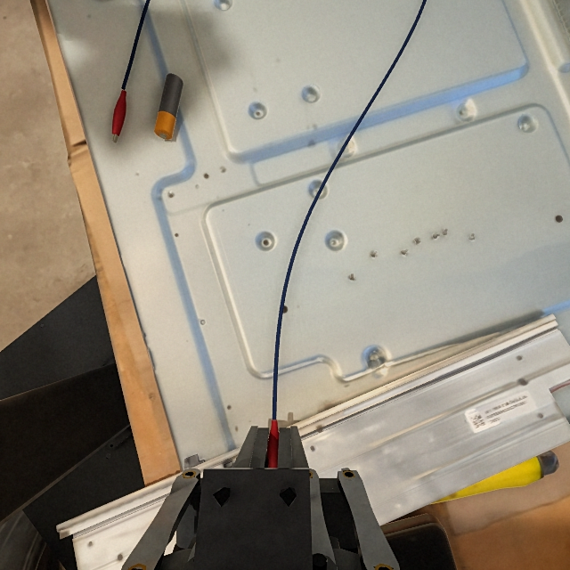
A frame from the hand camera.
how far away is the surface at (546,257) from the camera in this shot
Approximately 240 millimeters.
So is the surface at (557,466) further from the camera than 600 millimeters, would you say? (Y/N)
N.
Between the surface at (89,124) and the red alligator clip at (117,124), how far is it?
Approximately 26 millimeters.
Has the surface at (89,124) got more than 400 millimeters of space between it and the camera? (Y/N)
N.
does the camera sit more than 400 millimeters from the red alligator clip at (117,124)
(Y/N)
N.
